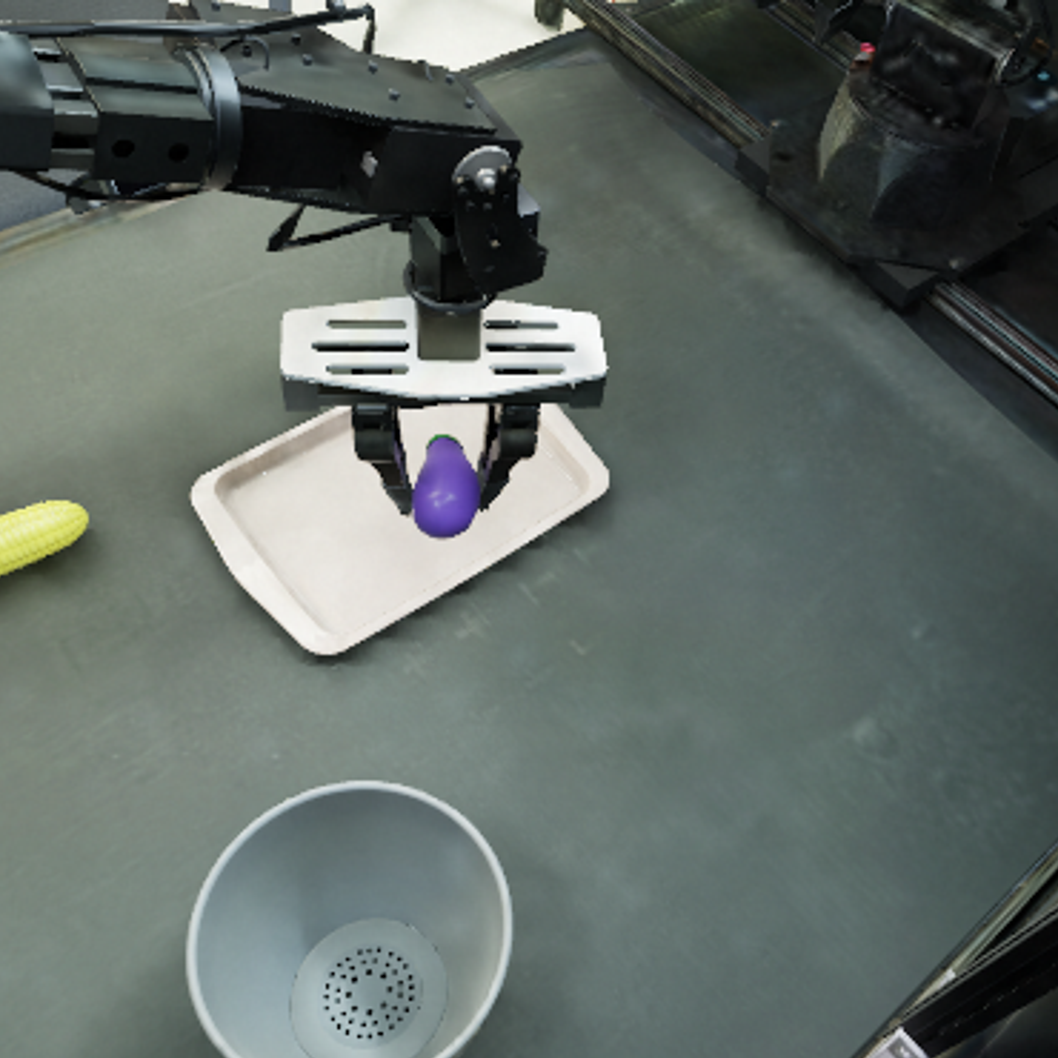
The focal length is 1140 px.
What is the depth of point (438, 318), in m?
0.510
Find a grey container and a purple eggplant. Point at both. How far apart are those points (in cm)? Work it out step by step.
Grey container: at (315, 862), depth ~ 51.8 cm
Purple eggplant: at (447, 490), depth ~ 59.1 cm
Difference in the image plane ~ 17.9 cm
Depth difference = 59.1 - 51.8 = 7.3 cm
Straight-line distance = sqrt(difference in the image plane**2 + depth difference**2) = sqrt(17.9**2 + 7.3**2) = 19.3 cm
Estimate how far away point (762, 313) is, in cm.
84.2
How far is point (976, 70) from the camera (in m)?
0.787
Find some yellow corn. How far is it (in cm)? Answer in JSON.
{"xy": [4, 533], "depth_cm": 61.4}
